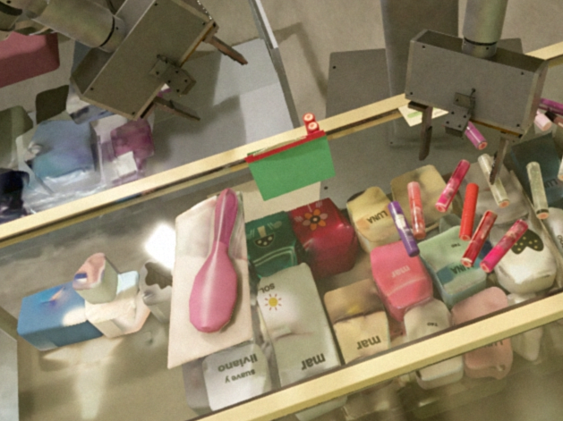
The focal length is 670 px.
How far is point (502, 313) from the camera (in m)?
0.834
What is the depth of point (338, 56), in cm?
184.1
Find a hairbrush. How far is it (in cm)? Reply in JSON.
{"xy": [195, 305], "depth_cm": 87.7}
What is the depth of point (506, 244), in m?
0.869
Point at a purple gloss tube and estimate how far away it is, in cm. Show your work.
Pixel: (409, 239)
Edge pixels: (399, 218), (415, 256)
Size in pixels = √((415 − 399)² + (256 − 218)²) = 41 px
Actual size ≈ 5.8 cm
Depth = focal length × actual size / size in pixels = 670 × 5.8 / 41 = 94.8 cm
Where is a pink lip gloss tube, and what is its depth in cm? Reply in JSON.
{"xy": [504, 246], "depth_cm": 86.8}
